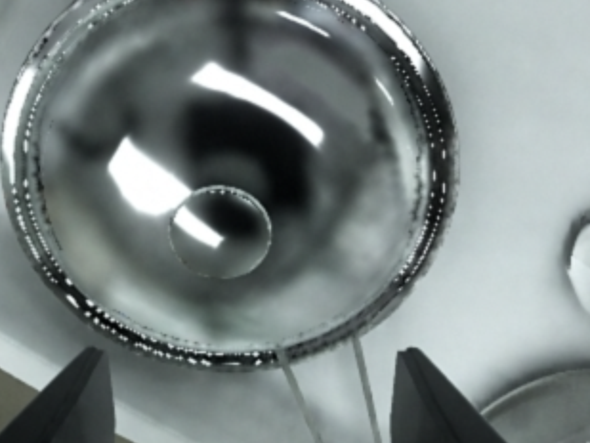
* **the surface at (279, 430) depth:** 18.9 cm.
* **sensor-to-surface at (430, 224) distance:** 13.4 cm.
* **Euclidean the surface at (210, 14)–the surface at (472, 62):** 7.0 cm.
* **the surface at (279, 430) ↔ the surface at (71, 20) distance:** 13.8 cm.
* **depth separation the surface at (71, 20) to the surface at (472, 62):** 3.7 cm.
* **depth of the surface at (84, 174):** 11.9 cm.
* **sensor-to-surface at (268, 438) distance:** 18.4 cm.
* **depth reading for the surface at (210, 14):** 10.8 cm.
